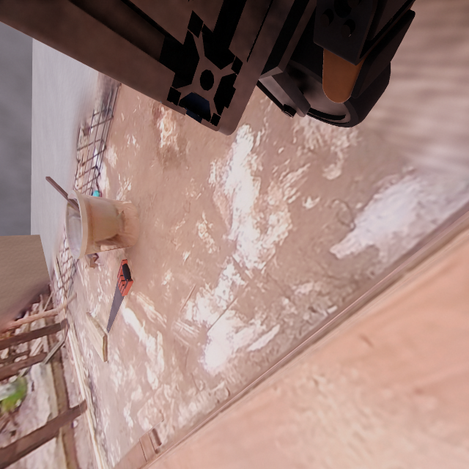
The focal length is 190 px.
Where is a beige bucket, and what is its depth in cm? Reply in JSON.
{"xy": [94, 232], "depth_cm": 64.9}
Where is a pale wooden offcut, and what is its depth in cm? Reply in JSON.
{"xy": [101, 335], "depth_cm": 105.1}
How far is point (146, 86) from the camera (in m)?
0.066
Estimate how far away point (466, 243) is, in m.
0.135
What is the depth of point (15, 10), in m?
0.043
